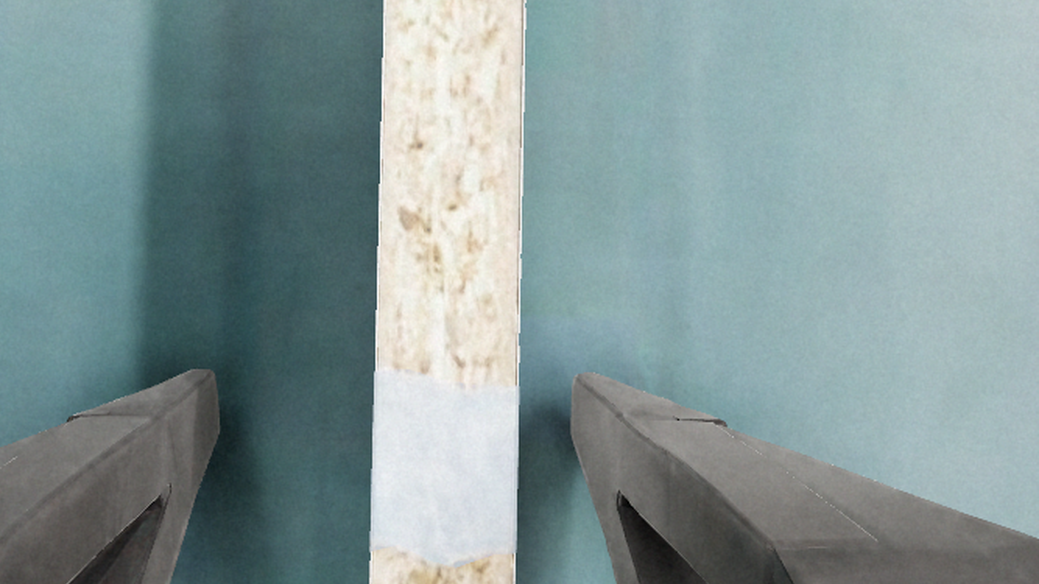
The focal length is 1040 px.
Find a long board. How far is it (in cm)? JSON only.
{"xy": [455, 148], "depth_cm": 12.0}
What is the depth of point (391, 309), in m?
0.119
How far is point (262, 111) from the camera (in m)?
0.172
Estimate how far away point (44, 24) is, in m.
0.172
